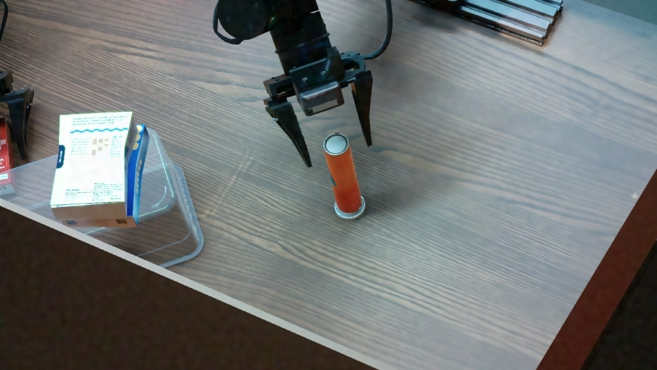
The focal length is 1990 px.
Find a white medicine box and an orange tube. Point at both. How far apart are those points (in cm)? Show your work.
White medicine box: at (112, 137), depth ≈ 210.4 cm
Orange tube: at (339, 142), depth ≈ 211.3 cm
Gap in the image plane ≈ 24.0 cm
Depth gap = 211.3 - 210.4 = 0.9 cm
Distance = √(gap in the image plane² + depth gap²) = √(24.0² + 0.9²) = 24.0 cm
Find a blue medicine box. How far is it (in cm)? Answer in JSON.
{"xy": [134, 159], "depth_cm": 213.5}
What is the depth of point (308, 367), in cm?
129.6
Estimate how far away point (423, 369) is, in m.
2.113
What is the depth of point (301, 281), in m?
2.185
